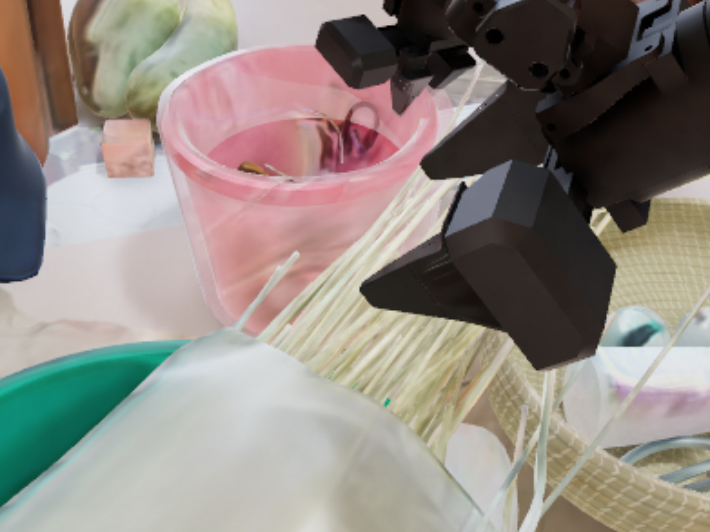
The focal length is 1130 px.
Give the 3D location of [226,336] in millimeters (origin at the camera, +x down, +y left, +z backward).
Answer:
(34, 62, -555)

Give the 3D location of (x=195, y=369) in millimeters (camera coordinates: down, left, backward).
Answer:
(48, 74, -530)

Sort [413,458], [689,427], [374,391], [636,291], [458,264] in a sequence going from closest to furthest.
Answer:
[458,264]
[413,458]
[374,391]
[689,427]
[636,291]

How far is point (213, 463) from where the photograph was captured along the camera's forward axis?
47.0 centimetres

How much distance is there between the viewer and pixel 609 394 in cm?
81.5

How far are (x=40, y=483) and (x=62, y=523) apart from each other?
0.034 m

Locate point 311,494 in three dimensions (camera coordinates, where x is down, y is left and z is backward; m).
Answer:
(0.090, 0.017, -0.452)

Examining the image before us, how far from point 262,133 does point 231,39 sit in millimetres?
295

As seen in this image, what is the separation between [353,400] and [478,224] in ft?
0.529

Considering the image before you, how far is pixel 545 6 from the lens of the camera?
347 millimetres

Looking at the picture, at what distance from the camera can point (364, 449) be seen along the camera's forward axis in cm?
47.0

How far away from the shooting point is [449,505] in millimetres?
470

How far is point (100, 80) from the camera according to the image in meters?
1.200

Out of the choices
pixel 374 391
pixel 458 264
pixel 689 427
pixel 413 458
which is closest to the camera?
pixel 458 264

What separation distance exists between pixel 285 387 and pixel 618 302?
1.767ft

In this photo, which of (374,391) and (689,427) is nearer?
(374,391)

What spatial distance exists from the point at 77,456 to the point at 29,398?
10.0 centimetres

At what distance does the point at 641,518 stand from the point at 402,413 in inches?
10.35

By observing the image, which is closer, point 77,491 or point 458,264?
point 458,264

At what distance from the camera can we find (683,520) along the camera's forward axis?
721mm

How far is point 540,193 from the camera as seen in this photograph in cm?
35.8

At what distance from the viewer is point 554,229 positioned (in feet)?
1.169

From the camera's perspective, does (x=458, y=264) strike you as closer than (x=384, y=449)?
Yes
